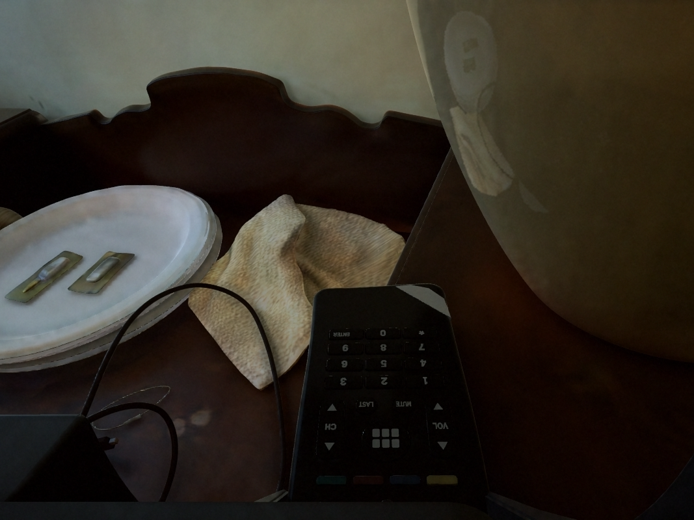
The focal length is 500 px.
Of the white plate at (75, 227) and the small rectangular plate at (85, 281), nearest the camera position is the small rectangular plate.
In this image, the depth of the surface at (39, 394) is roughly 15.9 in.
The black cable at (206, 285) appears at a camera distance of 15.6 in.
